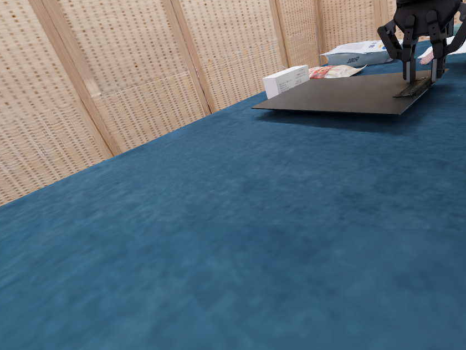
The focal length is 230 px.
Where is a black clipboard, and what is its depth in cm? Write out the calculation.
Pixel: (388, 87)
Edge pixels: (254, 105), (425, 91)
Size in pixels = sqrt((425 - 254)^2 + (105 - 91)^2) = 172 px
Physical size: about 32.3 cm
Depth = focal length * physical size / size in pixels = 230 * 32.3 / 172 = 43.2 cm
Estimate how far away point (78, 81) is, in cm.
94.7
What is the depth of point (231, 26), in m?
1.16
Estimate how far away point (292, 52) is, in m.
1.38
